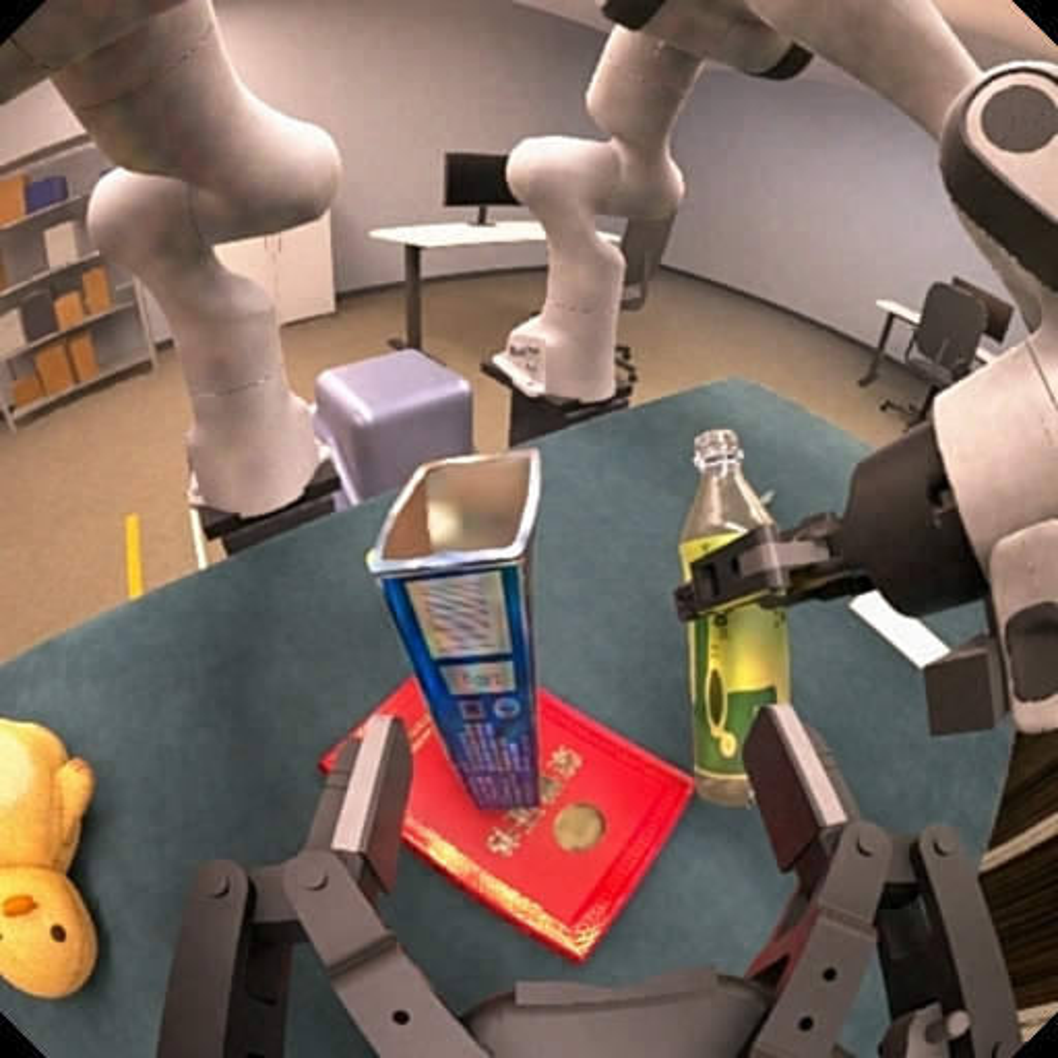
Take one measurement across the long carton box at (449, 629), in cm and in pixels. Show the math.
True span ≈ 4.5 cm
Endpoints: (395, 629), (535, 629)
Apparent span = 535 - 395 = 140 px
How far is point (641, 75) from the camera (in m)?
0.359
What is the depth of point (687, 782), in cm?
30.3
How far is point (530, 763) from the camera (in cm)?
23.2
